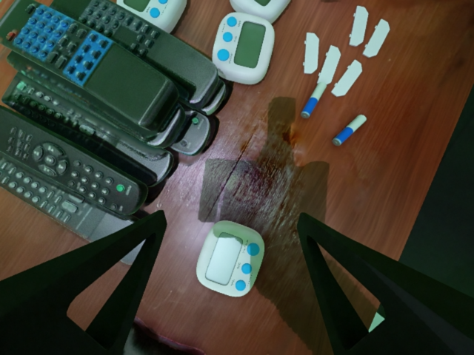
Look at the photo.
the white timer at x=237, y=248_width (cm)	6.5
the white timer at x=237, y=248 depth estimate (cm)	16.4
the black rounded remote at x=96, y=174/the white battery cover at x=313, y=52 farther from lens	white battery cover
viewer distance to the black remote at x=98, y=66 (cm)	12.5
